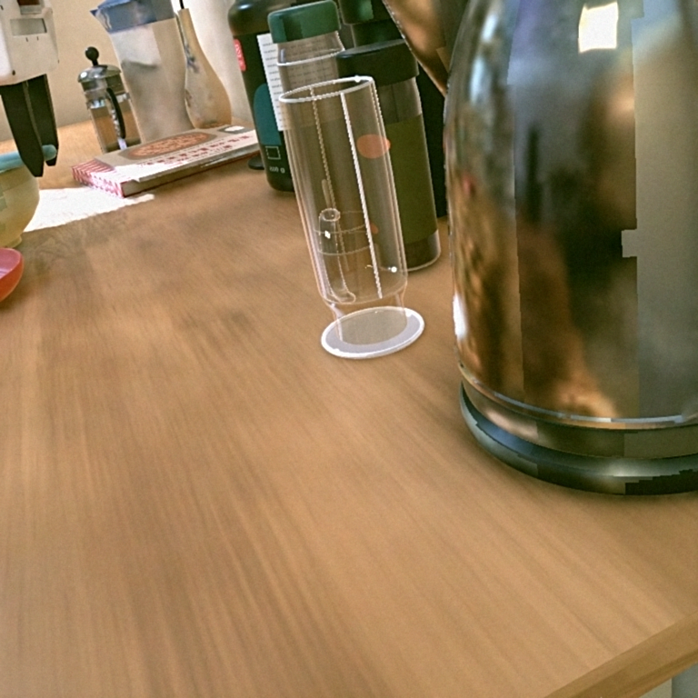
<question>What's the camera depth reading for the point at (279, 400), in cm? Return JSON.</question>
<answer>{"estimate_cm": 41.4}</answer>
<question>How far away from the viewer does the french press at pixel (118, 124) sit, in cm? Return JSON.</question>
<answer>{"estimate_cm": 119.8}</answer>
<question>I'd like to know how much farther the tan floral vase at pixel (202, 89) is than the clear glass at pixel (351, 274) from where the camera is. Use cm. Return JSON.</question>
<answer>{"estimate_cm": 80.7}</answer>
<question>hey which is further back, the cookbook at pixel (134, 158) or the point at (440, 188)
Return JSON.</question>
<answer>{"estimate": "cookbook at pixel (134, 158)"}</answer>
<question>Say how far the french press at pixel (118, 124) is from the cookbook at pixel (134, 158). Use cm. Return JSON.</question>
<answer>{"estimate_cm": 16.8}</answer>
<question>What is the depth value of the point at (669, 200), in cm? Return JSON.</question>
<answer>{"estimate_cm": 23.7}</answer>
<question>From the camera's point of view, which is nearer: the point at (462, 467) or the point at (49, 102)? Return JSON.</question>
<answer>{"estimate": "point at (462, 467)"}</answer>
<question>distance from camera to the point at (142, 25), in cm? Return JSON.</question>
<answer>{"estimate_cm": 119.7}</answer>
